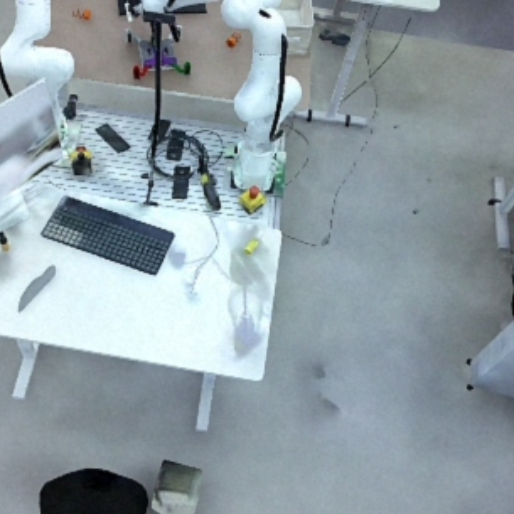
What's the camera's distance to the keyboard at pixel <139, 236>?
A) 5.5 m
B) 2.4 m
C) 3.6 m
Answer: B)
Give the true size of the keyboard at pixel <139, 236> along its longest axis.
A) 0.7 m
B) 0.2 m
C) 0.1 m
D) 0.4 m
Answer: D)
